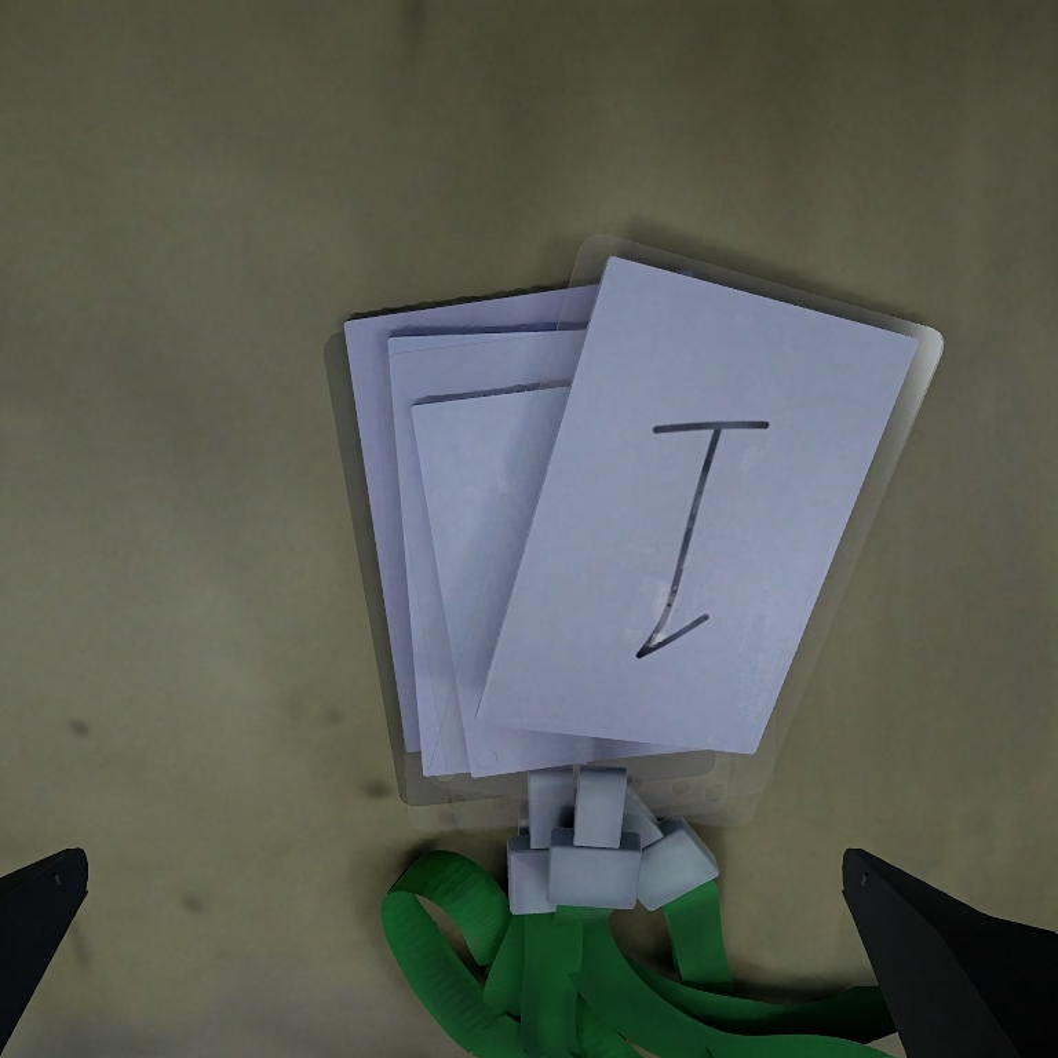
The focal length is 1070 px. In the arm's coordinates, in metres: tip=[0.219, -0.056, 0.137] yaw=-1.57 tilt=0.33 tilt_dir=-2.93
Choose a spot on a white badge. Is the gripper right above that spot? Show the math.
White badge: pixel (681, 620)
Going straight down, the gripper lands at: (464, 585)
Offset right in the picture ≈ 0.045 m
Offset up in the picture ≈ -0.006 m
Picture right, in the arm's axes = (cos(yaw), sin(yaw)) = (cos(-1.57), sin(-1.57)) = (0.001, -1.000)
Picture up, in the arm's axes = (-sin(yaw), cos(yaw)) = (1.000, 0.001)
Move = offset right × picture right + offset up × picture up = 0.045 × (0.001, -1.000) + (-0.006) × (1.000, 0.001) = (-0.006, -0.045) m
New position = tip + move = (0.219, -0.056) + (-0.006, -0.045) = (0.213, -0.101) m
Length of the move = √((-0.006)² + (-0.045)²) = 0.045 m
Lined up (within 0.02 m)? 0.045 ≥ 0.02, so no
